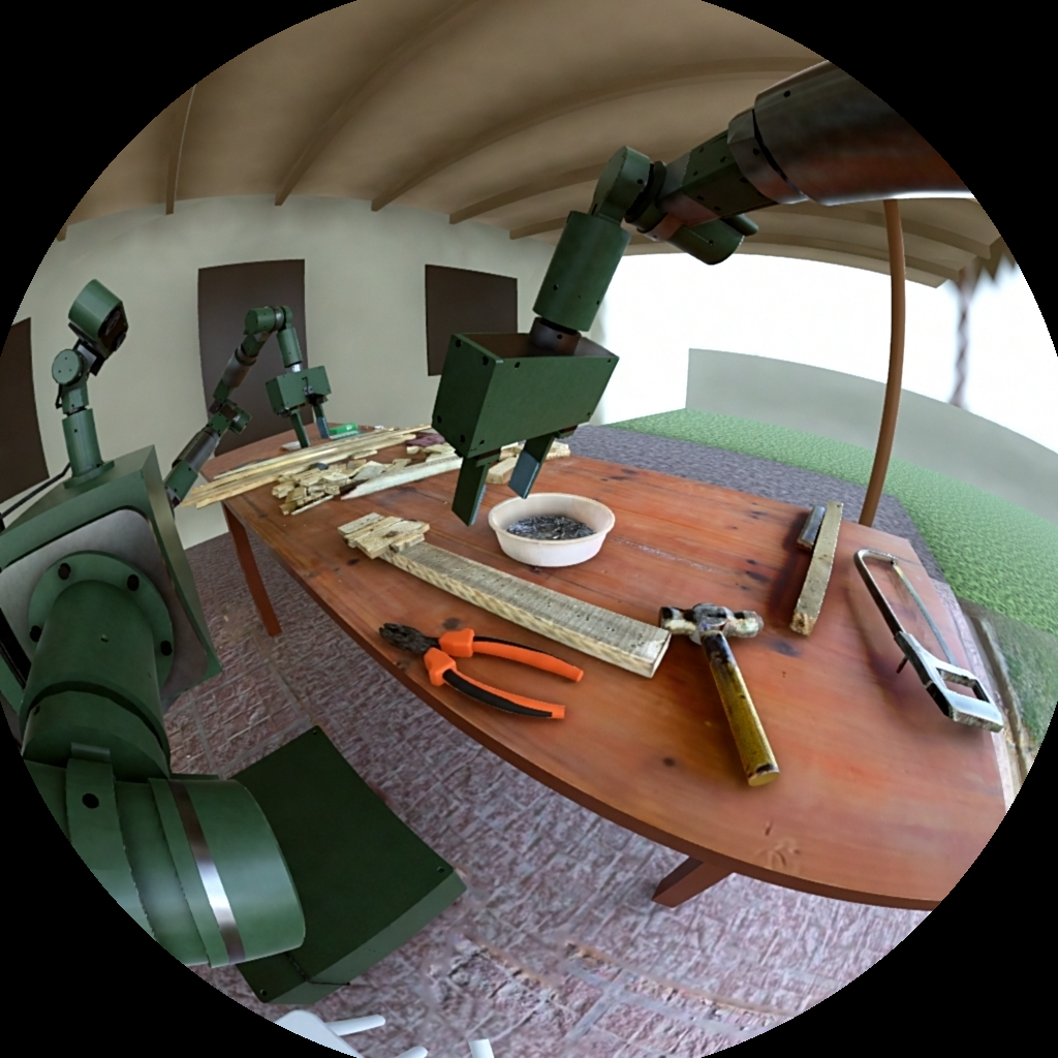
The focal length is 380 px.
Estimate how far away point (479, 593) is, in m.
0.401
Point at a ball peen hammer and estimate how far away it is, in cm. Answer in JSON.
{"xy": [751, 739], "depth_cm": 21.4}
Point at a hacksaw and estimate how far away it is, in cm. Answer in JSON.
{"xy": [927, 664], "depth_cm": 21.3}
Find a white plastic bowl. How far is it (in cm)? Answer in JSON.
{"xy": [583, 511], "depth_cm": 59.0}
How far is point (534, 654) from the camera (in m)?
0.325
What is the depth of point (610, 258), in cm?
19.7
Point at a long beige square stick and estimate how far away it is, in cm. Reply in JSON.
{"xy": [805, 616], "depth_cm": 33.2}
